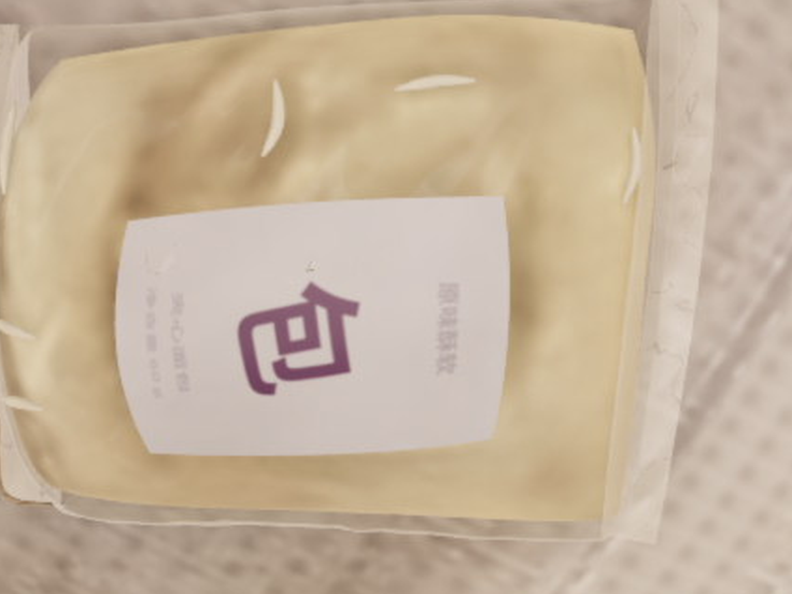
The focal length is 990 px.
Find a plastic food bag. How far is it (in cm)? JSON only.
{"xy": [277, 288], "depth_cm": 15.2}
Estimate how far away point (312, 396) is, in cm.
15.5
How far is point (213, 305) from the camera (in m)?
0.15
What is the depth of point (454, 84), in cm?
15.7
